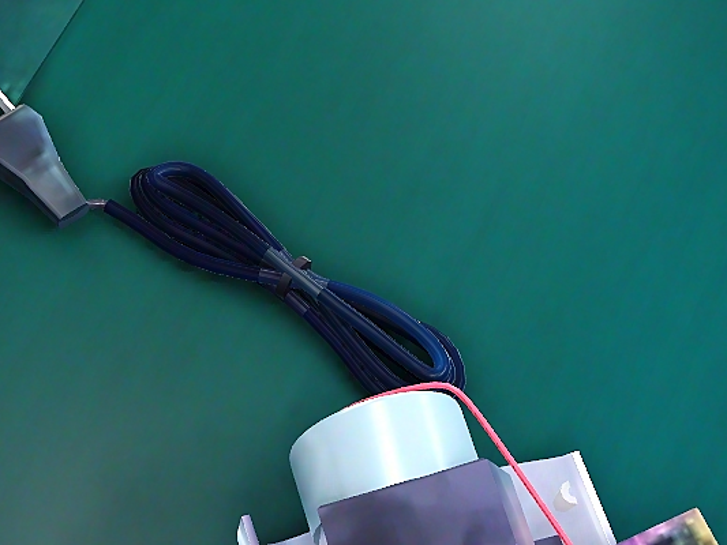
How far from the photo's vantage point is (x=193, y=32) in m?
0.670

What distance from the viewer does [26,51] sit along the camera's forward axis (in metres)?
0.658

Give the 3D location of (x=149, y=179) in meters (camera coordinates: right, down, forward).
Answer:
(-0.067, -0.029, 0.625)

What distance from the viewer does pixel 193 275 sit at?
0.625 meters

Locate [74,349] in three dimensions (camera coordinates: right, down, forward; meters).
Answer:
(-0.088, 0.024, 0.609)

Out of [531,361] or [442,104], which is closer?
[531,361]

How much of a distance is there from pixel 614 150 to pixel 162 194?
0.150 metres

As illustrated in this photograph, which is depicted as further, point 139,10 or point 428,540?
point 139,10

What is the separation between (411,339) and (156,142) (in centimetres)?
11.0

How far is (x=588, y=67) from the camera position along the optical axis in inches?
26.61

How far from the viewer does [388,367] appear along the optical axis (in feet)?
2.016

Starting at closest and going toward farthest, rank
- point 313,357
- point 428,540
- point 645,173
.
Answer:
1. point 428,540
2. point 313,357
3. point 645,173

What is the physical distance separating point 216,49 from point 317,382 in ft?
0.417

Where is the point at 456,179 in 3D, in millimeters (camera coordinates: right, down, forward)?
(30, -30, 650)

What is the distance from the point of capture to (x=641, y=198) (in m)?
0.652

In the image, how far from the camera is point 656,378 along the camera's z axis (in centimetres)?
62.0

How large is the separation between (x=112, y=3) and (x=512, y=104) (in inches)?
5.46

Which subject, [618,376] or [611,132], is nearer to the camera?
[618,376]

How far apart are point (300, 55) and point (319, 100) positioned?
19 millimetres

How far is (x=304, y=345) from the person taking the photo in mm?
616

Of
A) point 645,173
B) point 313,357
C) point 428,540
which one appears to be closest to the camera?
point 428,540

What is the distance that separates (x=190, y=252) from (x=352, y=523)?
13.5 centimetres

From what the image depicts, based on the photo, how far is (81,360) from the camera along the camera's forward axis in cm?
60.7
